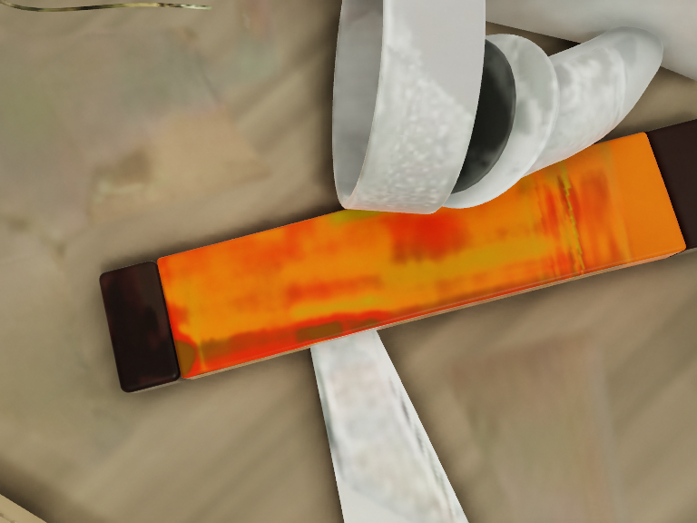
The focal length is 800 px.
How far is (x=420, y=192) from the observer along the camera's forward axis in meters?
0.24

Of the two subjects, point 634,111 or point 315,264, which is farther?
point 634,111

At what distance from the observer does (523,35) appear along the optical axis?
12.43 inches

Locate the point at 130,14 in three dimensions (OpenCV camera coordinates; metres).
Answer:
(-0.088, -0.100, 0.319)

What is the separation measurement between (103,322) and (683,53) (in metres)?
0.24

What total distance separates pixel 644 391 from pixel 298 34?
189 mm

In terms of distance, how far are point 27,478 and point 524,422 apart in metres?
0.18

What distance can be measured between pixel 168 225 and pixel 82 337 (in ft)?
0.17

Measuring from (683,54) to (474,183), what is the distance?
10.7 centimetres

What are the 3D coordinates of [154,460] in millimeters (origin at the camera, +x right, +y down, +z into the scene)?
(-71, 73, 291)

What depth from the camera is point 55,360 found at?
0.976 ft

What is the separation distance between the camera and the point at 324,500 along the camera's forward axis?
0.947 ft

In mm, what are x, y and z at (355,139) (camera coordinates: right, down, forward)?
(3, -46, 303)

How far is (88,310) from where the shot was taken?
300 millimetres

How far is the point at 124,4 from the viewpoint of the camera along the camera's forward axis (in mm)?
318

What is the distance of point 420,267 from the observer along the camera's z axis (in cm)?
28.2

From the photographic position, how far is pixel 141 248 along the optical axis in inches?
11.97

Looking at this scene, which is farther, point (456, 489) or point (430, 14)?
point (456, 489)

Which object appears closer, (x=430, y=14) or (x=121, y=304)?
(x=430, y=14)

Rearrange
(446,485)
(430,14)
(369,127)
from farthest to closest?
(369,127)
(446,485)
(430,14)

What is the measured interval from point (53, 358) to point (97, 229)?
2.04 inches

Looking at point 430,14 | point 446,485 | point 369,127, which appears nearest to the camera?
point 430,14

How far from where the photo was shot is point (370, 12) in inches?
11.68
